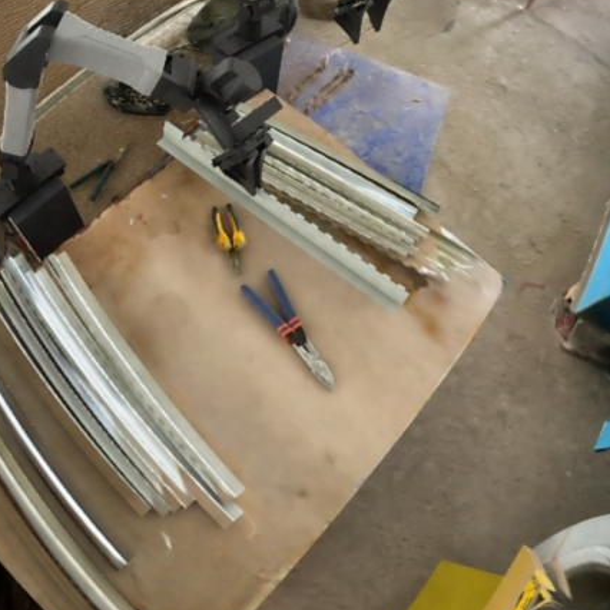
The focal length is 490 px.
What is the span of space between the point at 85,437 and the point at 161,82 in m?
0.584

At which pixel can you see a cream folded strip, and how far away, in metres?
[39,513], 0.717 metres

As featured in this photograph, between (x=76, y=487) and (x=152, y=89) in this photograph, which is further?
(x=76, y=487)

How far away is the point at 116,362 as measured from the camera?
32.30 inches

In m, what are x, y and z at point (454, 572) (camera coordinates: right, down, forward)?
(0.430, 0.826, 1.297)

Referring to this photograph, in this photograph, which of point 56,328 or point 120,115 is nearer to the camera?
point 56,328

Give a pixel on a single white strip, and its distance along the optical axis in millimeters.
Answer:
(35, 454), 737 millimeters

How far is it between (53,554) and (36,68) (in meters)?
0.764

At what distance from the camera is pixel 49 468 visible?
29.34 inches

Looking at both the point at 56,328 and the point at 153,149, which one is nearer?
the point at 56,328

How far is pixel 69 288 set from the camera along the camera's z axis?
33.63 inches

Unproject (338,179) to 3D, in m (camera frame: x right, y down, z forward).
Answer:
(0.069, -0.262, 1.001)

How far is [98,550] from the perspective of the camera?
27.46 inches

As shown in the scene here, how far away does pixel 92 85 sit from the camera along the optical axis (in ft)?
5.094

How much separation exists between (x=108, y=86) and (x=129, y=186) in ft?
1.504

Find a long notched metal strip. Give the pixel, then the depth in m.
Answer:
[320,245], 0.859 m

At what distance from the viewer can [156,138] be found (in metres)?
1.486

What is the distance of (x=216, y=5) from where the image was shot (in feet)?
5.175

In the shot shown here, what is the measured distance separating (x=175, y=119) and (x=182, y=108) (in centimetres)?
88.7

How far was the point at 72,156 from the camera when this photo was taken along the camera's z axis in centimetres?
145.9
